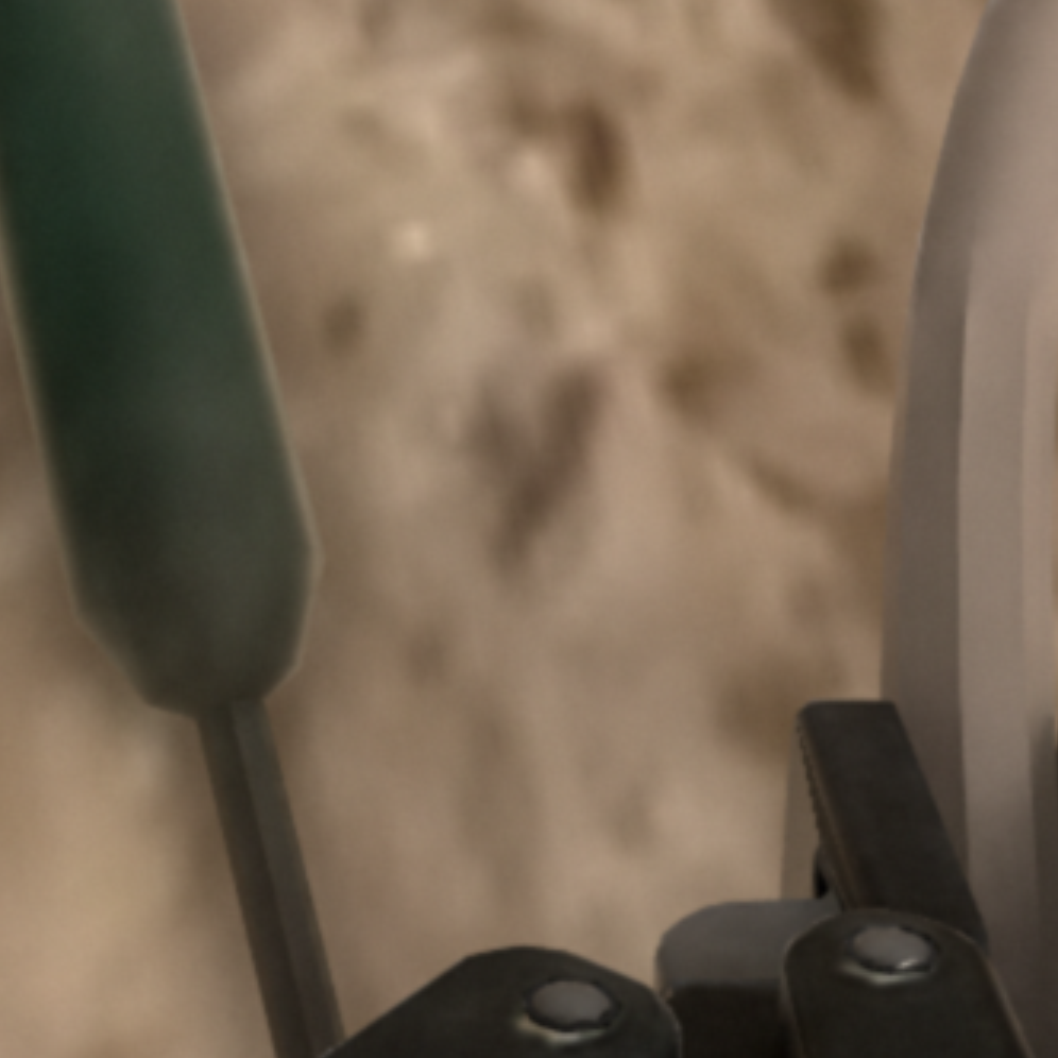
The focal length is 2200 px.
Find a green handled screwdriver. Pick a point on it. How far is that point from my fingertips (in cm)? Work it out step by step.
Where the fingertips would meet: pixel (961, 821), depth ≈ 16.6 cm
Green handled screwdriver: pixel (116, 326), depth ≈ 22.0 cm
Forward = object depth - fingertip depth = 22.0 - 16.6 = 5.4 cm
Right of the fingertips ≈ -7.4 cm
Down from the fingertips ≈ -3.9 cm
Total distance = √(forward² + right² + down²) = √(5.4² + (-7.4)² + (-3.9)²) = 10.0 cm
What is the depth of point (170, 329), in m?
0.221
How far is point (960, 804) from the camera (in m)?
0.156
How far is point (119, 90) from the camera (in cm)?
23.1
